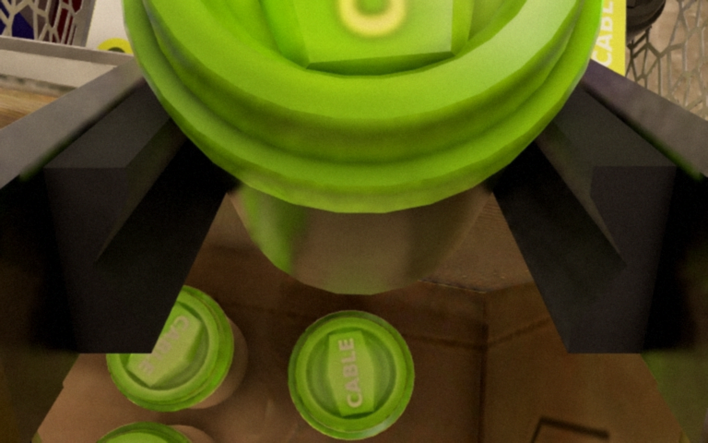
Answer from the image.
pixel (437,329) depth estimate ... 0.359 metres
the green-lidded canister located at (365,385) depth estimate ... 0.281 metres
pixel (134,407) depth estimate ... 0.348 metres
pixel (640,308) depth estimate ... 0.070 metres
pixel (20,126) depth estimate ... 0.074 metres
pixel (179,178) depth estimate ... 0.097 metres
